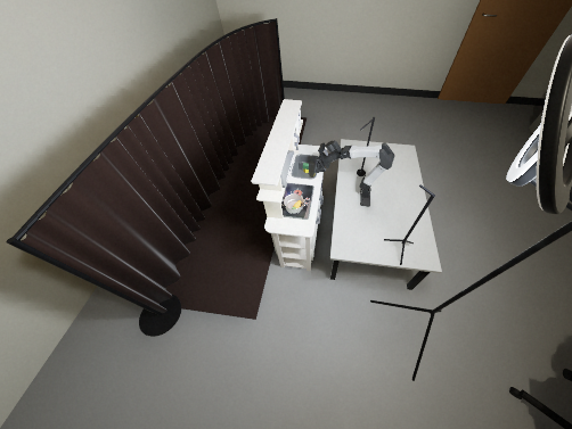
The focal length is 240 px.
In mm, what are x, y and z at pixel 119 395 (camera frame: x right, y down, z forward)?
(-912, 993, 1573)

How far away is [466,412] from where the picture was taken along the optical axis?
1.310 meters

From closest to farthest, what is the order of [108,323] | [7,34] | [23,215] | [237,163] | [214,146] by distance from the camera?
[7,34], [23,215], [108,323], [214,146], [237,163]

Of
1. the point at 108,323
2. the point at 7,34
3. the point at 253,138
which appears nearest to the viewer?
the point at 7,34

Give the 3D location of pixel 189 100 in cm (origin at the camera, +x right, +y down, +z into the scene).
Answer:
(-68.2, -84.5, 176.0)

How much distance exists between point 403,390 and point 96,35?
2.872 meters

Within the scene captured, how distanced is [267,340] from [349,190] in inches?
44.29

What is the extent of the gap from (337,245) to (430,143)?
1.976m

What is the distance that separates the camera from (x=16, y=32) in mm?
1250

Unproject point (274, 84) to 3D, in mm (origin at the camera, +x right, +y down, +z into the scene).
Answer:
(-118, -1499, 2623)

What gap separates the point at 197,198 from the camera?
2.107 m

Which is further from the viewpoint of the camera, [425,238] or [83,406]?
[83,406]

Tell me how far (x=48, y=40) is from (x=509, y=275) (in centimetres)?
327.8

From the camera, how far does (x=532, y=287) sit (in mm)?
1591

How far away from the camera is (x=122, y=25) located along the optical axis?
1733 millimetres

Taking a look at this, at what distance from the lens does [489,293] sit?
63.30 inches

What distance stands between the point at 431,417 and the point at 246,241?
1.578 meters

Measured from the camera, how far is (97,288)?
1.946 m

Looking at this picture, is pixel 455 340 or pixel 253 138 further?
pixel 253 138

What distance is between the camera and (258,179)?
1114 millimetres

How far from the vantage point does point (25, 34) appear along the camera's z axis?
1281mm

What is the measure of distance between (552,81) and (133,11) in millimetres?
2508

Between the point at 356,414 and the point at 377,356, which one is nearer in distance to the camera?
the point at 356,414
